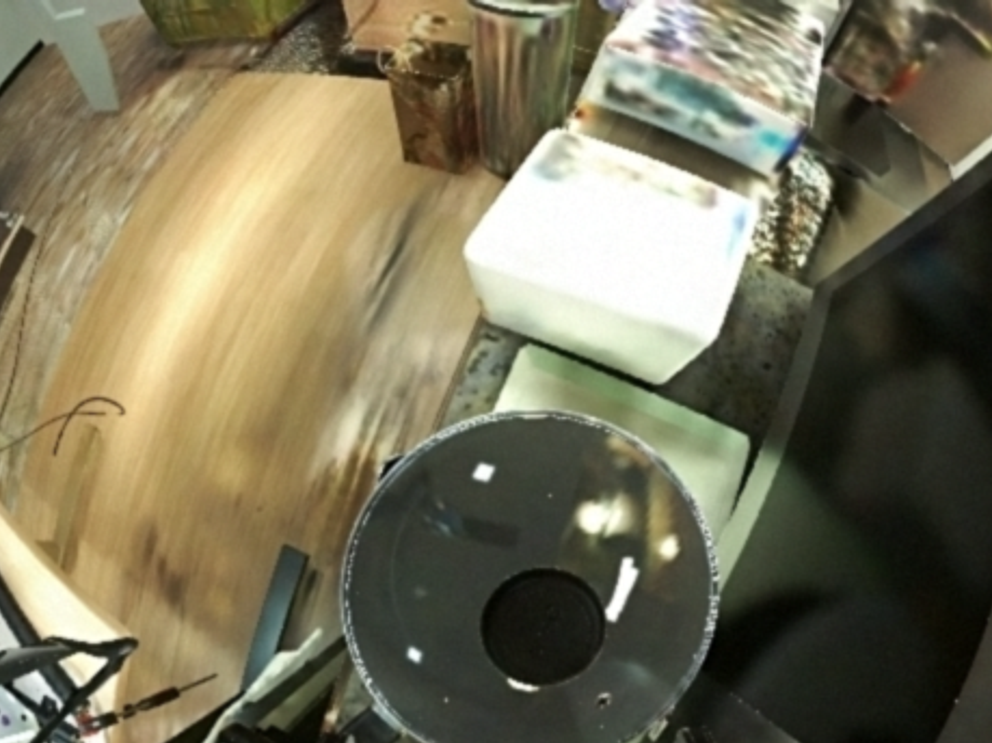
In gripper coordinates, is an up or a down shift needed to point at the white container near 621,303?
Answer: up
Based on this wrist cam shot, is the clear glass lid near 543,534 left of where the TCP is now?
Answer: no
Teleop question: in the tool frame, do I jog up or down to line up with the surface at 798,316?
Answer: up
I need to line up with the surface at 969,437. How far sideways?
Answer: right by 198 millimetres
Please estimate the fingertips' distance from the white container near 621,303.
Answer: 230 millimetres
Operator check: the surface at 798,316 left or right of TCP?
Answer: right
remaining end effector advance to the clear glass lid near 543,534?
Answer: 115 millimetres
